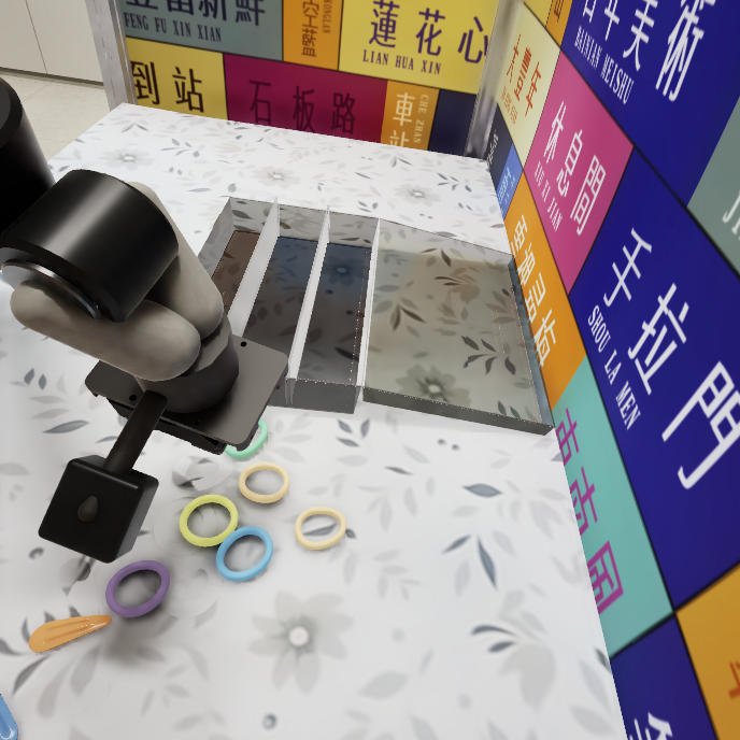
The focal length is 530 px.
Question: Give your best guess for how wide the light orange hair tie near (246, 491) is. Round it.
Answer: ~4 cm.

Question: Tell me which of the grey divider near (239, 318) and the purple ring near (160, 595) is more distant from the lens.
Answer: The grey divider.

